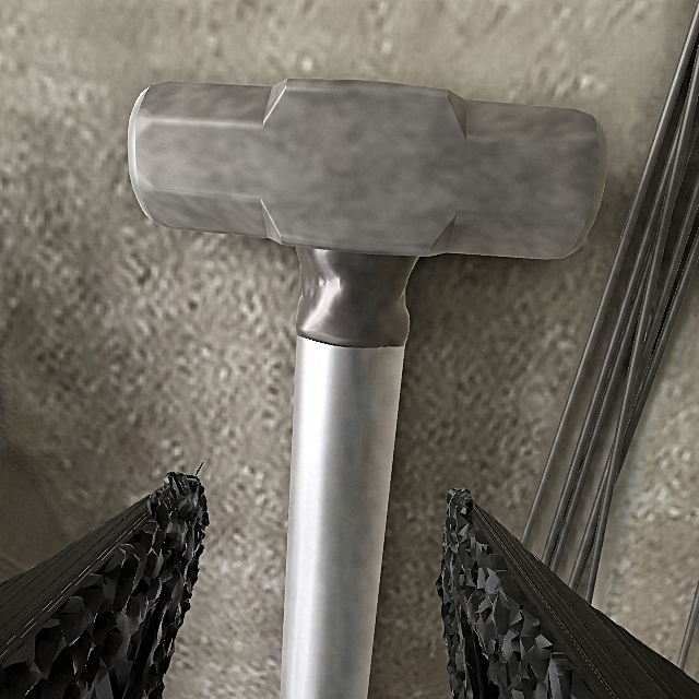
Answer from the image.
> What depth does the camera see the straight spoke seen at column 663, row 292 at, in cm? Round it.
12 centimeters
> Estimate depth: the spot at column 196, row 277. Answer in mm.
130 millimeters
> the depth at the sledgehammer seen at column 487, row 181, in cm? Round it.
9 centimeters
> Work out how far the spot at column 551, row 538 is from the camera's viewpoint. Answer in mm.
140 millimeters
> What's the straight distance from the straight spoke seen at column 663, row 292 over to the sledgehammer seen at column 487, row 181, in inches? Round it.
2 inches
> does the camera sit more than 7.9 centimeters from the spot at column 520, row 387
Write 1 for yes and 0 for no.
1
